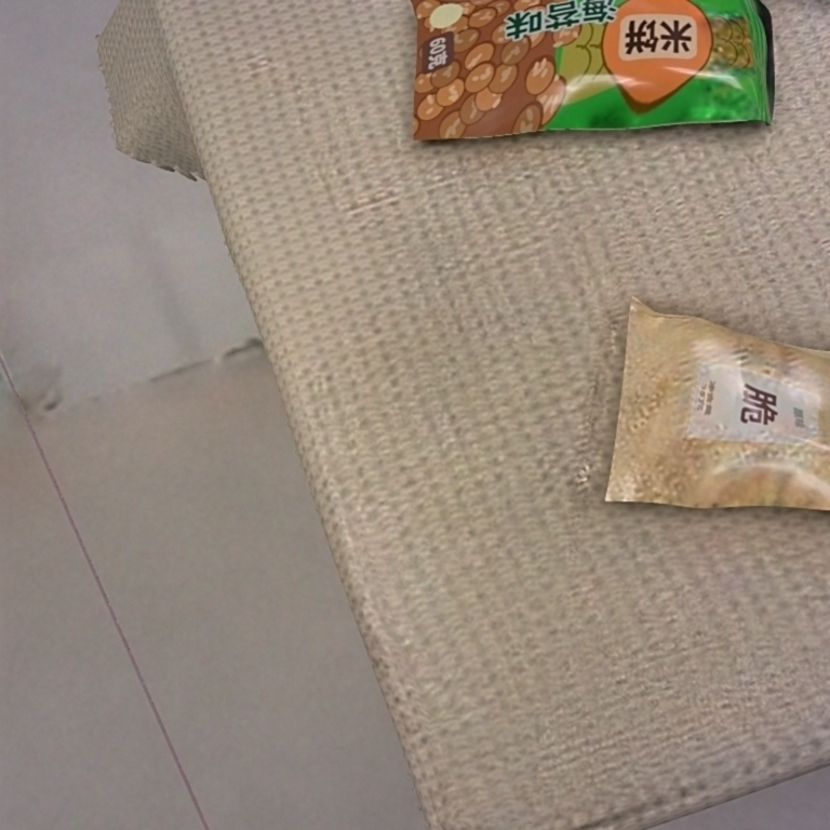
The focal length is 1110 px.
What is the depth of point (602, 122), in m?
0.648
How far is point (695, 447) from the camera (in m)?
0.575
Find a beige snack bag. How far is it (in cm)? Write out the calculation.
Position in the image: (758, 416)
Opposite edges: (717, 507), (739, 332)
Size in the image = √((739 - 717)² + (507 - 332)²) = 176 px
Physical size ≈ 9.5 cm
Distance from the camera = focal length × physical size / size in the image = 1110 × 9.5 / 176 = 59.9 cm
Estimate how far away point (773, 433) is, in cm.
57.1
